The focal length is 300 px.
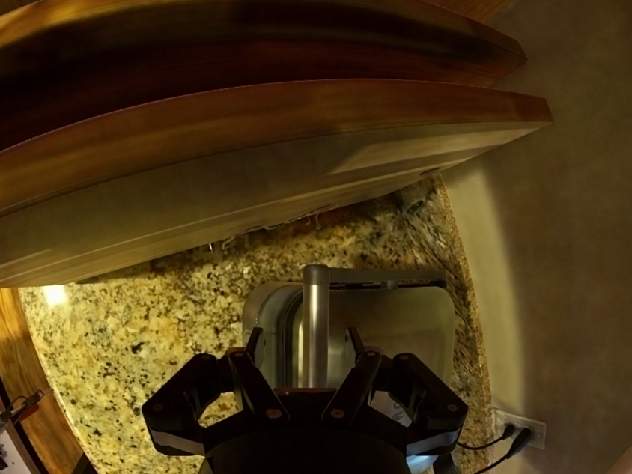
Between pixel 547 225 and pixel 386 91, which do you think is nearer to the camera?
pixel 386 91

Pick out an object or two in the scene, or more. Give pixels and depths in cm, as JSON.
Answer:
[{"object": "brown wooden board", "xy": [34, 237], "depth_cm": 8.9}]

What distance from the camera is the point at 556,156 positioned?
0.858 feet

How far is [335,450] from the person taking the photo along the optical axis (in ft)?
0.209

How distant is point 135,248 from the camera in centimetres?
21.6

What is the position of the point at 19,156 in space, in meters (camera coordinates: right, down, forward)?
(-0.097, -0.025, 0.061)

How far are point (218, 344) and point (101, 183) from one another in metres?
0.350

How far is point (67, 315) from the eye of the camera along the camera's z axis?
297mm

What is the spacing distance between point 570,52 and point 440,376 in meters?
0.408

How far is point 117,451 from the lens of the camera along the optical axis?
0.289 m

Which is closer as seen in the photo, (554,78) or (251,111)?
(251,111)

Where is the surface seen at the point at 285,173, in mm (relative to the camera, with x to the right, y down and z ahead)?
(-15, -31, 143)

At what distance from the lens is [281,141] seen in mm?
98

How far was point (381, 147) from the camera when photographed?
0.147 metres

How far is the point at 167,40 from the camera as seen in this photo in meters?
0.110

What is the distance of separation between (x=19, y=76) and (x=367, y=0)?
0.186m

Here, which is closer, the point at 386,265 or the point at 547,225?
the point at 547,225

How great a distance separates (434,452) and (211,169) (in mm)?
150
